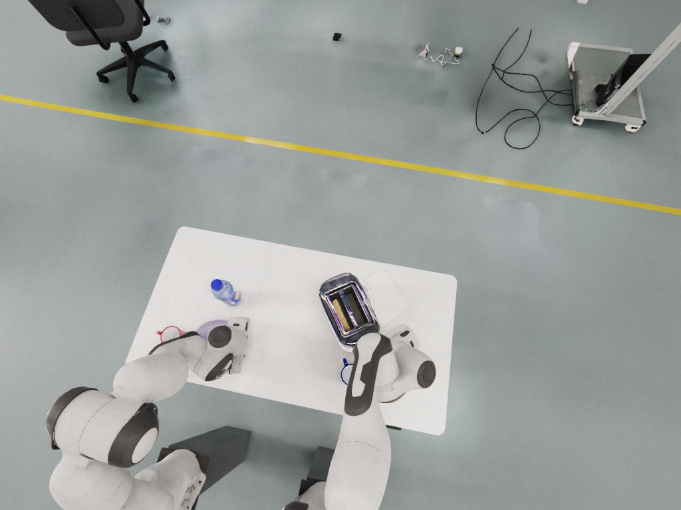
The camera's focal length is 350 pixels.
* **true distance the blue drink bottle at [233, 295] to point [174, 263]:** 1.1ft
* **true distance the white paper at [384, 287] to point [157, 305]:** 3.0ft
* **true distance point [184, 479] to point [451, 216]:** 6.4ft
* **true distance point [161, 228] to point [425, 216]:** 5.7ft
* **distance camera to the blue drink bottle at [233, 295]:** 4.4ft
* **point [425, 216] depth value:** 7.5ft
